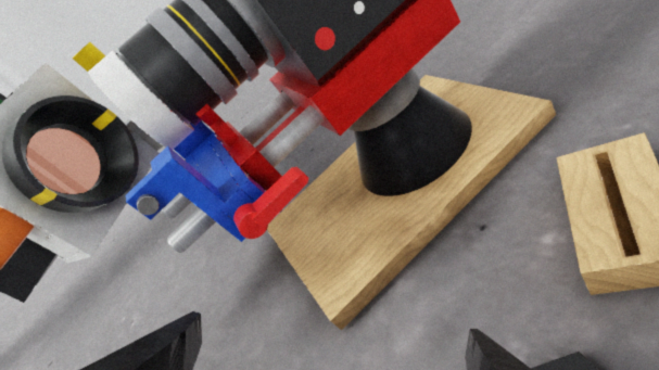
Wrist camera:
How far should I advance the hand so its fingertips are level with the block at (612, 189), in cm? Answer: 9.7 centimeters forward.
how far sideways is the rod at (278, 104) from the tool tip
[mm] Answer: Looks like 46 millimeters left.
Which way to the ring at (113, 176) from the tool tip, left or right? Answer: I'm going with left.
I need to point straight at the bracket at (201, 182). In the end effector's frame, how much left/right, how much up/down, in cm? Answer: Go 6.7 centimeters left and 2.4 centimeters up.
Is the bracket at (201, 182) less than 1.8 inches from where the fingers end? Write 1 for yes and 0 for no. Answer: 0
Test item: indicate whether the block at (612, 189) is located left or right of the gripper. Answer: Right, no doubt.
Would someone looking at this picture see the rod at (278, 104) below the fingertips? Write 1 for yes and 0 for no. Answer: 0.
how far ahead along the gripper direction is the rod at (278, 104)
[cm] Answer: Close to 17.3 centimeters.
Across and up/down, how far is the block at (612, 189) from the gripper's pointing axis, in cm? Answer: You'd move 13.1 centimeters right and 1.9 centimeters up.
